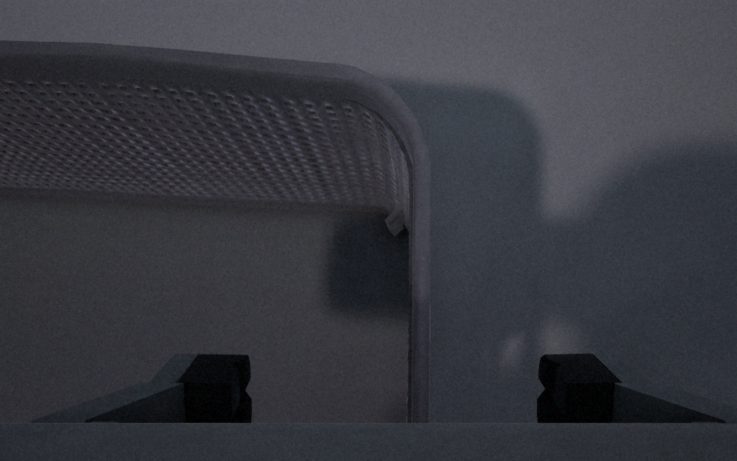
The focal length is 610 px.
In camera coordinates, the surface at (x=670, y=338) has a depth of 23.7 centimetres.
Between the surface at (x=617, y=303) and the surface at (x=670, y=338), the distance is 2.3 centimetres.
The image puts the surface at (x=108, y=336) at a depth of 26.5 centimetres.
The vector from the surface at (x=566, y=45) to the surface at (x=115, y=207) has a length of 20.6 centimetres.
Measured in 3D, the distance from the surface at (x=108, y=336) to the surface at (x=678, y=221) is 24.0 centimetres.
